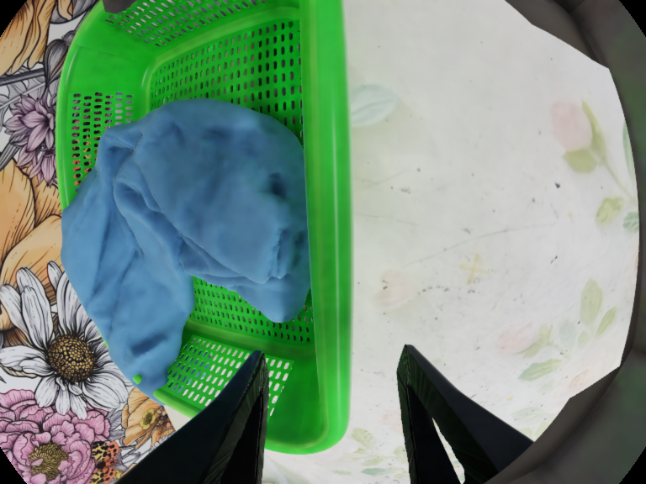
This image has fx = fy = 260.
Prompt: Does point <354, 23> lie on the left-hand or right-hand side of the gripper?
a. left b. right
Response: b

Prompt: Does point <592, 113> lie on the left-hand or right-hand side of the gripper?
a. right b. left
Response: a

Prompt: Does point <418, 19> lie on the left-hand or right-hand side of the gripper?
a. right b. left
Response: a

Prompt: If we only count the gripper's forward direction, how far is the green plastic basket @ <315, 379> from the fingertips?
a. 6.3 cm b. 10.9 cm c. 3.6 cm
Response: a

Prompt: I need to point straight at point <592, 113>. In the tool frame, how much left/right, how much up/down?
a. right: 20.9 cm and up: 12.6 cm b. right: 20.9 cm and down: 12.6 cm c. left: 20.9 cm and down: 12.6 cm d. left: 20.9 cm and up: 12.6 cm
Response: a

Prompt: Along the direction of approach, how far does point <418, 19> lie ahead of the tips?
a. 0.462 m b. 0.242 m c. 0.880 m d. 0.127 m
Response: d

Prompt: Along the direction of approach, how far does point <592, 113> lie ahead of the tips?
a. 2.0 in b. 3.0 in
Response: b

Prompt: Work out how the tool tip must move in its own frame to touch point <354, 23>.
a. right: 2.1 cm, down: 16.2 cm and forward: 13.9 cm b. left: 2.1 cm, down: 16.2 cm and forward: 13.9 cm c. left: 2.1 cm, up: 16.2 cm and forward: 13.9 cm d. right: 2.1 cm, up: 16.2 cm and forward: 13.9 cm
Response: d

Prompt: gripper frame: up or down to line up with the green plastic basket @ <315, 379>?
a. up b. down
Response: b

